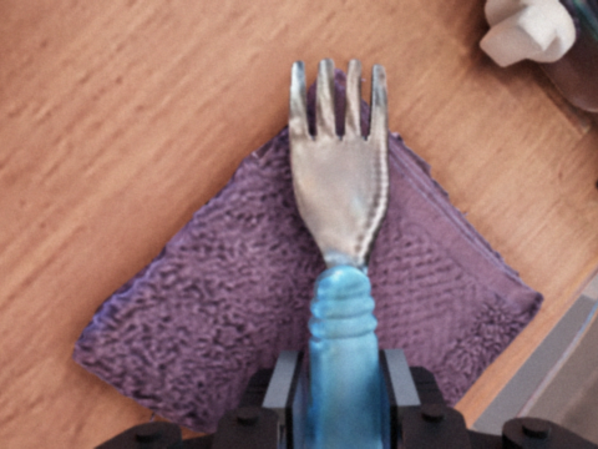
**How far is the fork @ (x=334, y=165) to the point at (x=238, y=281) (m)? Reply in plain English.**
approx 0.042m

**More than 0.2m between the camera and the point at (x=552, y=417)?**
Yes

**What's the range from the camera to the fork @ (x=334, y=165) (m)? Reply in plain English.**
Roughly 0.145m.

**Estimate how far from the lens the point at (x=329, y=429) is. Measure in m. Reply in plain English.**
Around 0.142m.

**please estimate depth for the point at (x=419, y=193)
Measure in m. Reply in plain English.**
I'd estimate 0.161m.

**How far from the camera would you say the point at (x=322, y=207) is (m)? Reply in plain English.**
About 0.145m from the camera.

**Please report the distance between the lens and the point at (x=246, y=265). Measure in m. Reply in plain English.**
It's 0.154m away.

**How far from the camera would you say the point at (x=238, y=281) is (m)? Reply in plain English.**
Depth: 0.155m.

